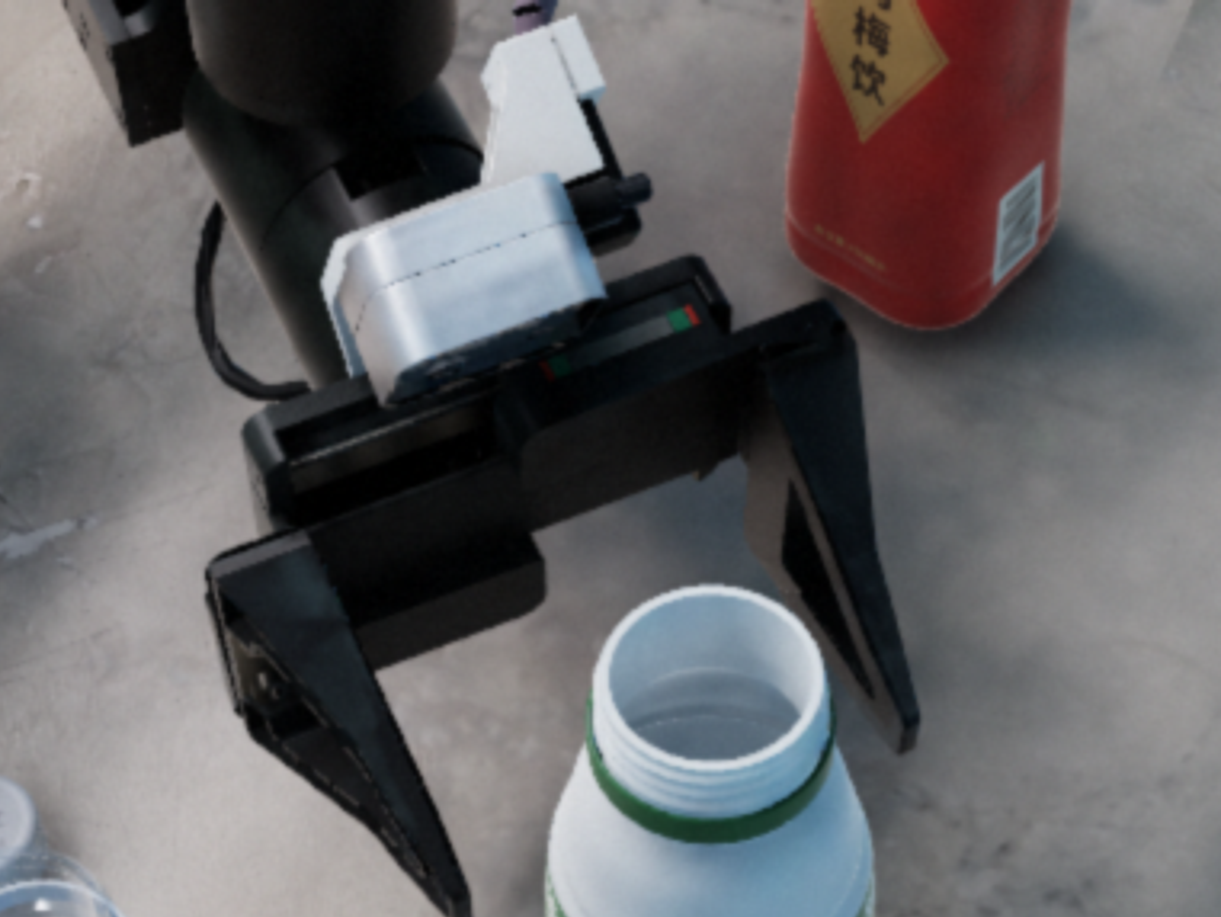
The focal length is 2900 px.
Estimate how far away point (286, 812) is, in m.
0.68
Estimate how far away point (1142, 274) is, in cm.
75.4
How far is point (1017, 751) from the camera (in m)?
0.68
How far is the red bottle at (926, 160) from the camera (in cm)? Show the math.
Physical size ≈ 6.8 cm
Edge pixels: (788, 151), (1060, 169)
Size in pixels = sqrt((1060 - 788)^2 + (169 - 151)^2) = 273 px
Distance from the camera = focal length * physical size / size in pixels = 2900 * 6.8 / 273 = 72.2 cm
